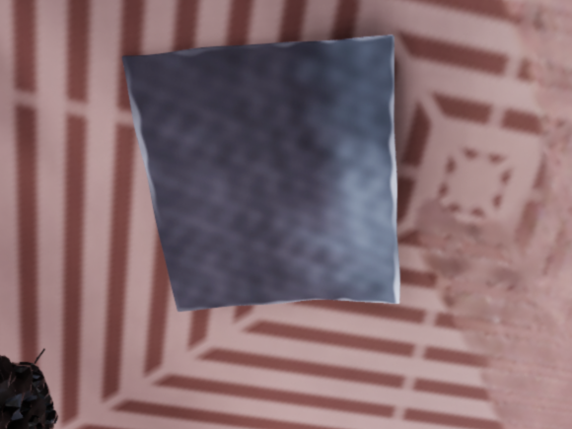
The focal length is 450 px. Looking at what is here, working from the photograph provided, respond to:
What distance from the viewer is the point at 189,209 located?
128 mm

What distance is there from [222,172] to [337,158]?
0.032 m

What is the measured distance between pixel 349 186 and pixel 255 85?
3.7cm

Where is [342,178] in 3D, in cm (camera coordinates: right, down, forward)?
(1.6, -1.0, 12.1)

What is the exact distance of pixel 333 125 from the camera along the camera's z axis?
11.6cm

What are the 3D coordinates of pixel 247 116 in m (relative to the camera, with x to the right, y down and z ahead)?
(-0.010, -0.026, 0.118)

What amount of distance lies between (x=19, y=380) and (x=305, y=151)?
0.079 metres

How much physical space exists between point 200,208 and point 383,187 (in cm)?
5.1

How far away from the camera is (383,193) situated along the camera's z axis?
119mm

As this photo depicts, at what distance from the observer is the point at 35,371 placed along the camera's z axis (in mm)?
79

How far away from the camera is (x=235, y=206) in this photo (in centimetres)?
12.7

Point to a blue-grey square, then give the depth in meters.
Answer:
(319, 127), 0.117 meters

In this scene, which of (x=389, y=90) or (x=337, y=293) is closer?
(x=389, y=90)

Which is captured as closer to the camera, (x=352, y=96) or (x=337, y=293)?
(x=352, y=96)

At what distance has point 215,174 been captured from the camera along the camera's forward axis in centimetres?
12.4

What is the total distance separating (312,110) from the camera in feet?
0.379

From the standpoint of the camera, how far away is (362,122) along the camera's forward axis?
0.371 feet
